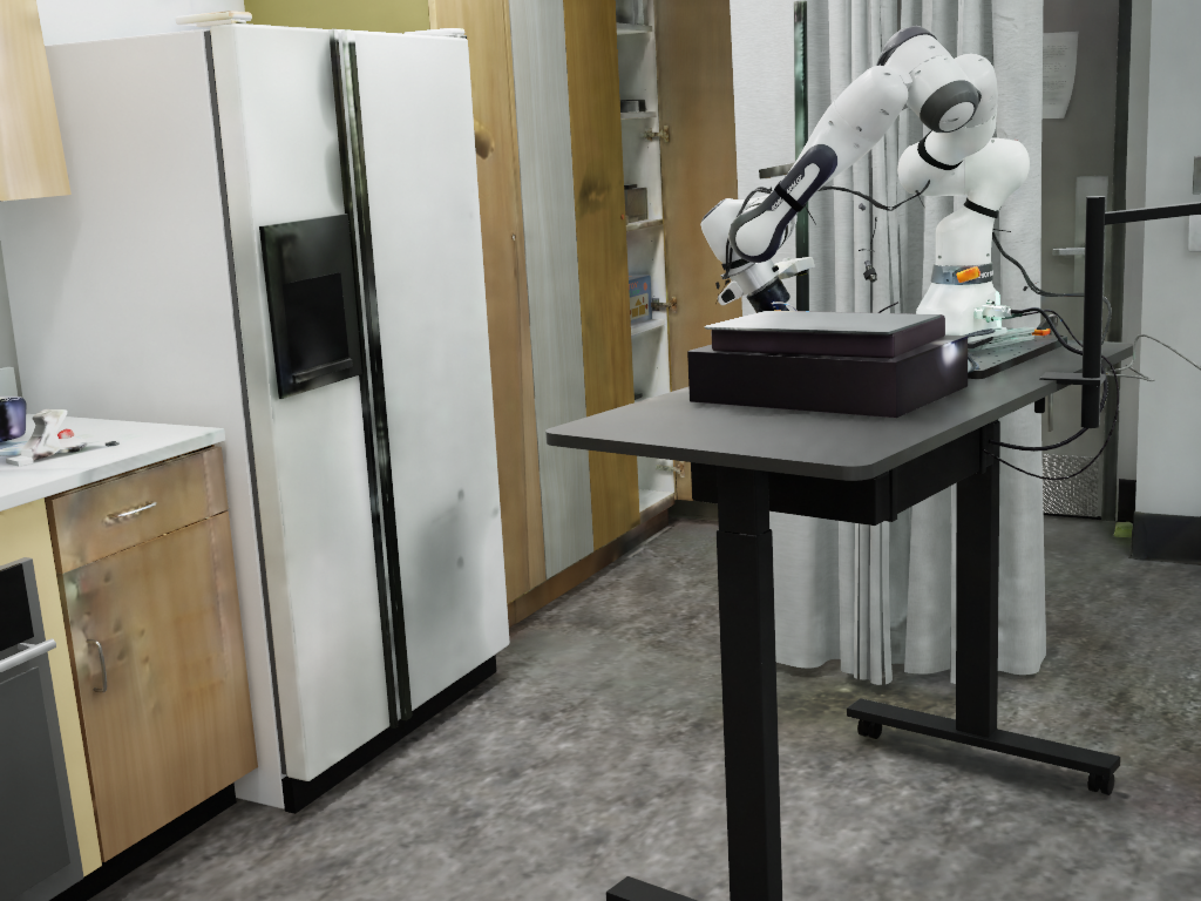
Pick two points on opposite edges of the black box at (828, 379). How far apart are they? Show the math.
Actual size ~ 49.1 cm
Edges: (688, 386), (967, 373)
Size in the image = sqrt((967 - 688)**2 + (386 - 373)**2) = 279 px
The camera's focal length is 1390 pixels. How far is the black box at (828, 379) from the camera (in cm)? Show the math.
Distance from the camera = focal length * actual size / size in the image = 1390 * 49.1 / 279 = 244.6 cm
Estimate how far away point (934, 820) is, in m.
2.94
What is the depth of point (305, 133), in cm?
292.2
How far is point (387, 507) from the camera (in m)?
3.23
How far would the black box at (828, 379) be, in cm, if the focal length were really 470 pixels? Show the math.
Distance from the camera = focal length * actual size / size in the image = 470 * 49.1 / 279 = 82.7 cm
